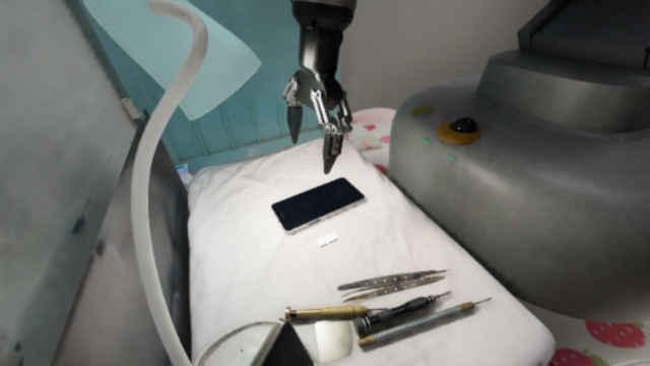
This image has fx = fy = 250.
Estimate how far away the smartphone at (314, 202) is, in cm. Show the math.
Real size ~ 15.0 cm
Endpoints: (278, 219), (353, 186)
Apparent size = sqrt((353 - 278)**2 + (219 - 186)**2) = 82 px
Depth = focal length * real size / apparent size = 250 * 15.0 / 82 = 45.7 cm
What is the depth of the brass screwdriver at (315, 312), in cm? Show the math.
Real size ~ 9.2 cm
Endpoints: (285, 313), (367, 312)
Apparent size = sqrt((367 - 285)**2 + (313 - 312)**2) = 82 px
Depth = focal length * real size / apparent size = 250 * 9.2 / 82 = 28.0 cm
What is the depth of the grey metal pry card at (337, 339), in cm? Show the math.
Real size ~ 3.7 cm
Endpoints: (317, 343), (352, 337)
Apparent size = sqrt((352 - 317)**2 + (343 - 337)**2) = 36 px
Depth = focal length * real size / apparent size = 250 * 3.7 / 36 = 25.7 cm
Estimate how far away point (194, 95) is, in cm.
21.2
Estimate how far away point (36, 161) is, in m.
0.405
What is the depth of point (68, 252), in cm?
41.9
